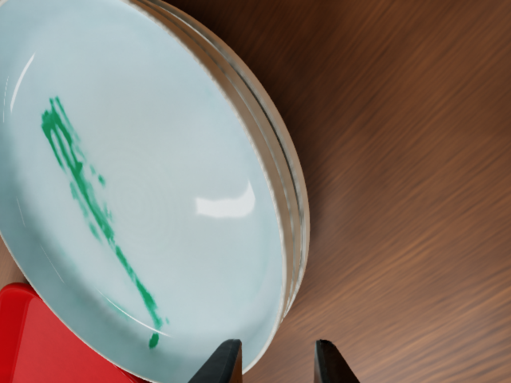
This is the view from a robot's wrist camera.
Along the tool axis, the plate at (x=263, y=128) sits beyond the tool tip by 0.057 m.
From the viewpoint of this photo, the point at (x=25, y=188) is 0.211 m away.
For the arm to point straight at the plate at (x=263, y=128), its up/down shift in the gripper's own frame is 0.047 m up.
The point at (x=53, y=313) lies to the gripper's left.
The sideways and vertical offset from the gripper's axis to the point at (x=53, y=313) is 0.181 m left and 0.120 m down.
